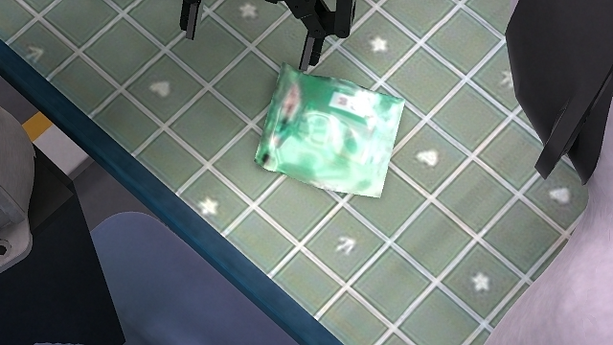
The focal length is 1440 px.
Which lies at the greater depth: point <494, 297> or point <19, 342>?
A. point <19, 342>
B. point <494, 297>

A.

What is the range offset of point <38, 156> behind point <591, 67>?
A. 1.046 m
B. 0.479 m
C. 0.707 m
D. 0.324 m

C.

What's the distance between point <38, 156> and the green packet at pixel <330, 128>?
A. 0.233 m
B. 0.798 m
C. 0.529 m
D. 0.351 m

A.

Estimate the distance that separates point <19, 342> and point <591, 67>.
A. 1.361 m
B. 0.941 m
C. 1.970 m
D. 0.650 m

B.

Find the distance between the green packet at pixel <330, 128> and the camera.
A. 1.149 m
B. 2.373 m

A.

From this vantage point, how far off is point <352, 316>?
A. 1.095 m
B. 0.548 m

A.

